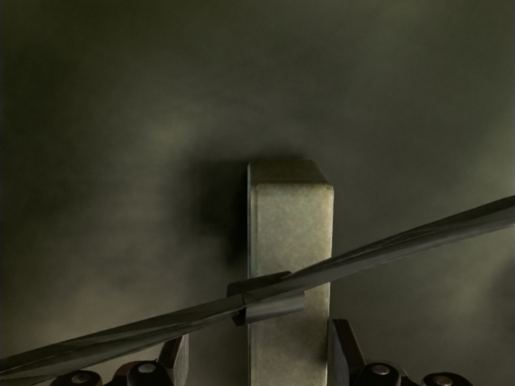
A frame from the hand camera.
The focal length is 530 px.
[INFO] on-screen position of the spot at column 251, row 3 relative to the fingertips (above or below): above
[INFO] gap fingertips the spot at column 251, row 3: 5.6 inches
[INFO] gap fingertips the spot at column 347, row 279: 2.5 inches
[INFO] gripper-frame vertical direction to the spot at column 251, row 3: up
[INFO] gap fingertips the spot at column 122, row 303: 3.2 inches
